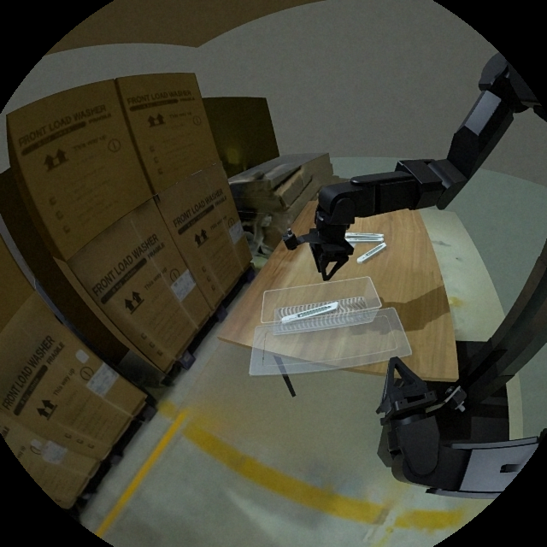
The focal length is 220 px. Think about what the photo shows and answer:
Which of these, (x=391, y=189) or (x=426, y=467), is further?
(x=391, y=189)

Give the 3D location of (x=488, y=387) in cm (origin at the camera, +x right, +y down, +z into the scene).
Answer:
(68.0, 36.1, 37.7)

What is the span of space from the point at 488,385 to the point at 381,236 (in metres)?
0.672

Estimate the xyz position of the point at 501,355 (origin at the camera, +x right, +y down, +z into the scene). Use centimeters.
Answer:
(74.3, 26.6, 39.3)

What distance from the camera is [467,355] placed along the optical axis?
2.274 feet

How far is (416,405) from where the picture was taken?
201 millimetres

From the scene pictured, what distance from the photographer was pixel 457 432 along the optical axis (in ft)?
1.544

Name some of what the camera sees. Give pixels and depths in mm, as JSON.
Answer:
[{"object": "clear plastic case", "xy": [365, 287], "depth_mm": 549}, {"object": "clear plastic lid", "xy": [349, 336], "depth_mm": 366}]

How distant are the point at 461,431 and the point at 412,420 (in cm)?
75.3

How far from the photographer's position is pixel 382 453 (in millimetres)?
599

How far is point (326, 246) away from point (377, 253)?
1.234 ft

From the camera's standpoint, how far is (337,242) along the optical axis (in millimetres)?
422

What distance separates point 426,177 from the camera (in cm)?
36.3

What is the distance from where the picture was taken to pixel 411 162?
15.34 inches

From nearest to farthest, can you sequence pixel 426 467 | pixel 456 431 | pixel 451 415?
pixel 426 467 → pixel 456 431 → pixel 451 415

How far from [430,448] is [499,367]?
0.502m

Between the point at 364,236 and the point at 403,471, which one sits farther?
the point at 364,236

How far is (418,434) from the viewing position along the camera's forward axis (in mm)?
177
